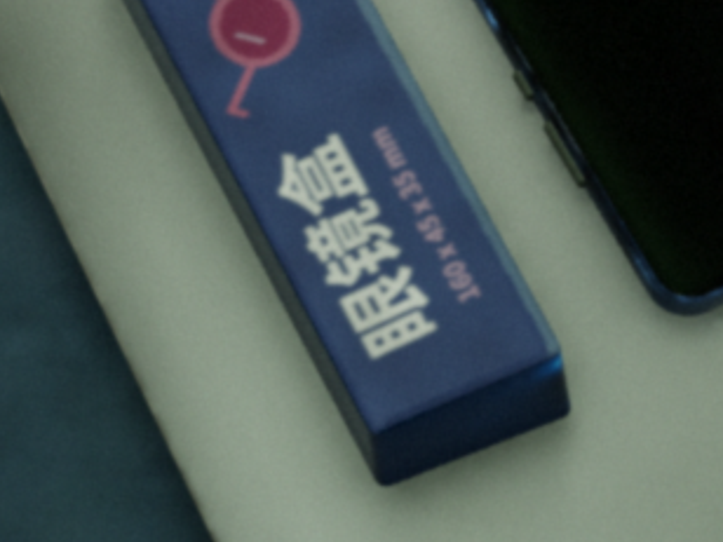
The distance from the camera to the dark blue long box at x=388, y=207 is 16.0 inches.
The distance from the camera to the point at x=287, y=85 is 16.5 inches.
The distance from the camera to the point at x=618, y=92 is 17.5 inches.
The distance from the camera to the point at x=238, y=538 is 16.4 inches.
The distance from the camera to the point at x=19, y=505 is 17.3 inches.
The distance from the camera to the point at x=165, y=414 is 16.9 inches.
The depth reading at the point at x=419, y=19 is 18.4 inches.
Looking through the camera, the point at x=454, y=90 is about 18.0 inches away.
